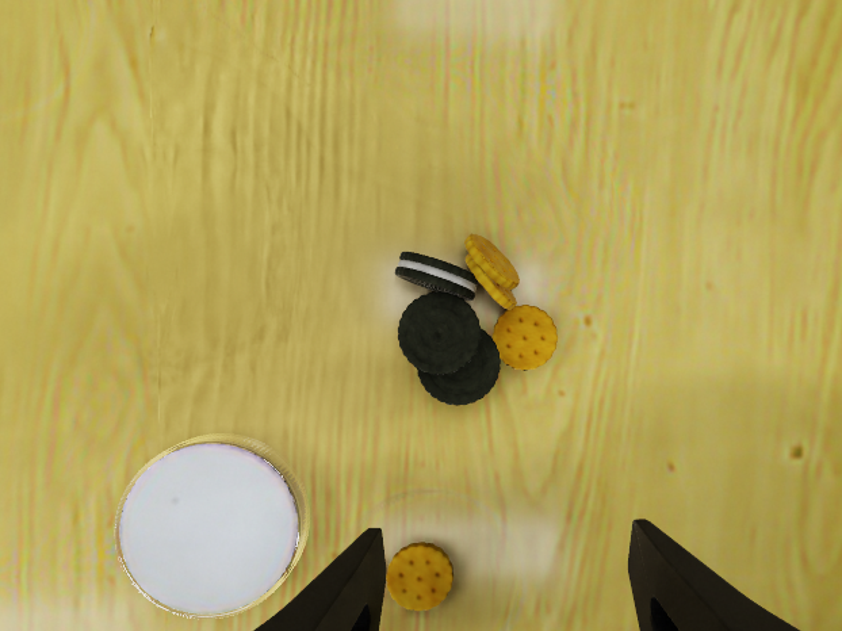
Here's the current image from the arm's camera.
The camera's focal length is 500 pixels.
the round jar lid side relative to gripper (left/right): left
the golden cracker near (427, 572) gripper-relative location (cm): left: 3.6, then down: 12.4, then forward: 10.9
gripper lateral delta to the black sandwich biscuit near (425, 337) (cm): left: 3.4
